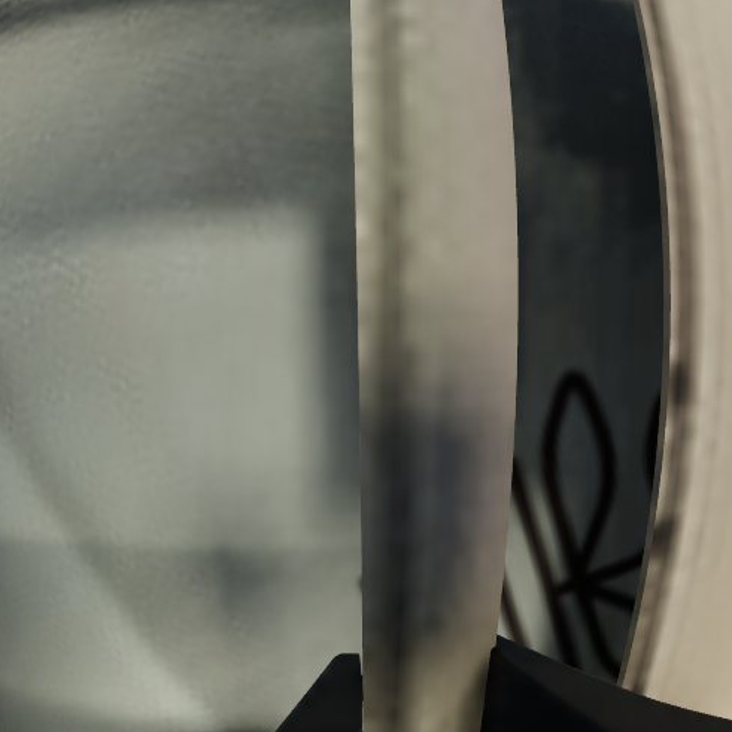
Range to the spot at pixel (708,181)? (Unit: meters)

0.054 m

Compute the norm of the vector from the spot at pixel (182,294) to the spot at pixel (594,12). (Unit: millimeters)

117 mm

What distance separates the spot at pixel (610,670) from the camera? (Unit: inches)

4.6 in

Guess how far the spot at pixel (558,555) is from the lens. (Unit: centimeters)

11.5 cm

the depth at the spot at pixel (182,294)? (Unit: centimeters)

10.9 cm

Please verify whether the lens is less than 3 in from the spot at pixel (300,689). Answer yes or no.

no

